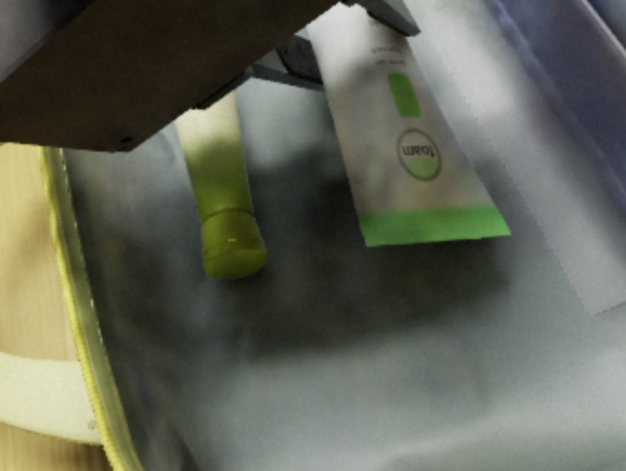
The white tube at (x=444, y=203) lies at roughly 28.1 centimeters from the camera.
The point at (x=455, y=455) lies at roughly 28.4 centimeters from the camera.
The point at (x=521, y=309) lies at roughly 30.5 centimeters from the camera.
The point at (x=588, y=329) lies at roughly 30.0 centimeters from the camera.
